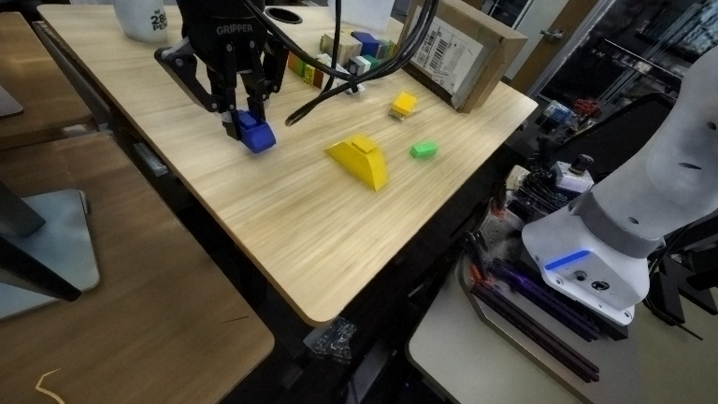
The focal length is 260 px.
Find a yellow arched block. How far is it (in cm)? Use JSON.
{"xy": [356, 149], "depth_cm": 34.9}
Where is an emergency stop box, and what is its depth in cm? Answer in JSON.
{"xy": [575, 181], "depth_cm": 66.5}
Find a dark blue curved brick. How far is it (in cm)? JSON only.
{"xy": [257, 136], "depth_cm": 31.2}
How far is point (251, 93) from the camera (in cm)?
31.4
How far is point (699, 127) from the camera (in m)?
0.335
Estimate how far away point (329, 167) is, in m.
0.372
